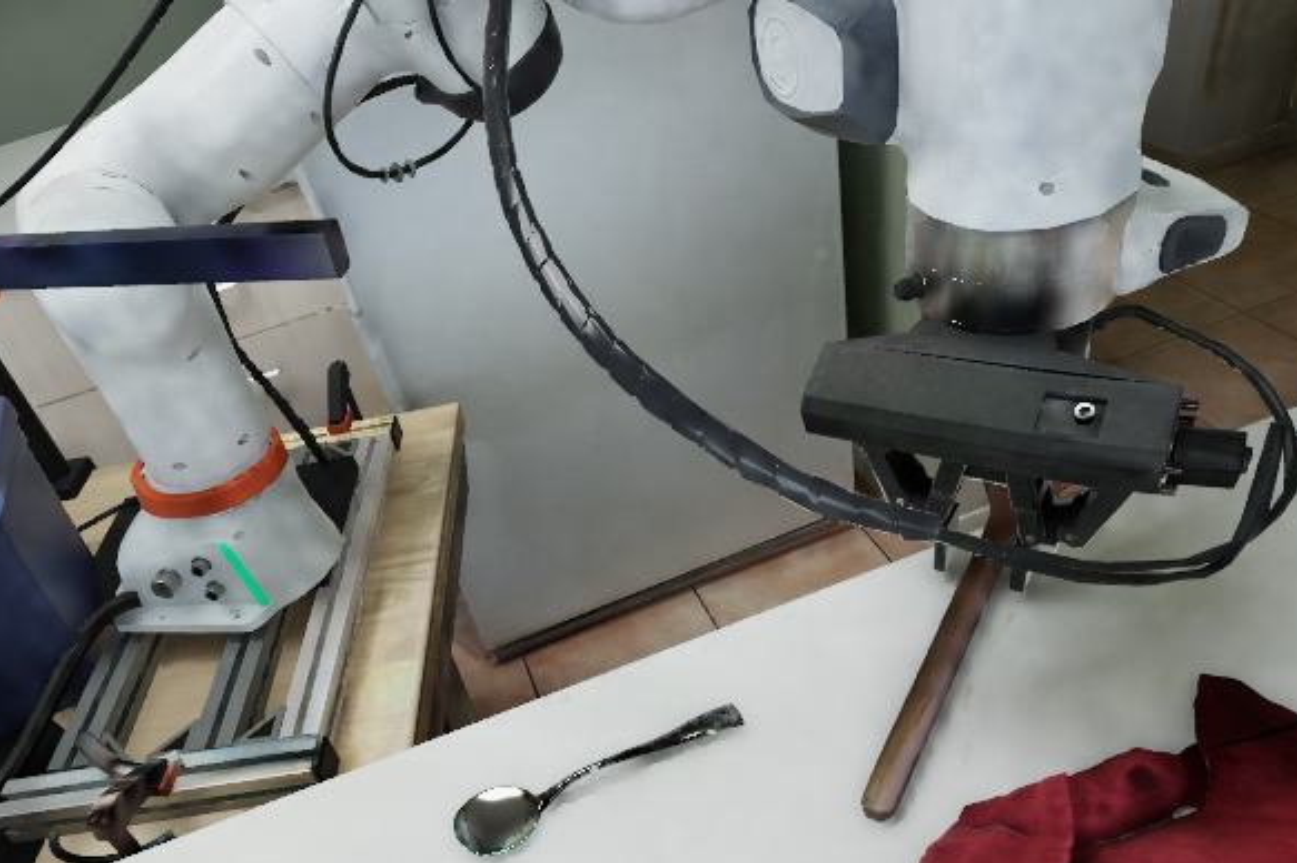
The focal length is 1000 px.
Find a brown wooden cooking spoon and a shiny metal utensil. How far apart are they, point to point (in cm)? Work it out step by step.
Brown wooden cooking spoon: pixel (933, 686), depth ~ 50.1 cm
Shiny metal utensil: pixel (501, 824), depth ~ 50.3 cm
Difference across the image ~ 22.8 cm
Depth difference = 50.3 - 50.1 = 0.2 cm
Distance = sqrt(difference across the image**2 + depth difference**2) = sqrt(22.8**2 + 0.2**2) = 22.8 cm
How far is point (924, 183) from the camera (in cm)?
39.6
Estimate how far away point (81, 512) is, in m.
1.20
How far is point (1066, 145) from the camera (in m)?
0.35
